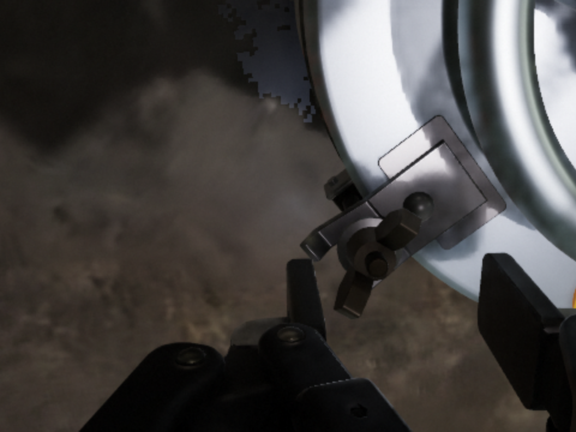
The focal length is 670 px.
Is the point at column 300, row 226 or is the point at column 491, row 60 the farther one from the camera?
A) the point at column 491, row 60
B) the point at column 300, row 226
B)
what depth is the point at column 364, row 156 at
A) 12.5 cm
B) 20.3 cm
B)
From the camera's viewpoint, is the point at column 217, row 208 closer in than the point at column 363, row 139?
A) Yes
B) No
B)
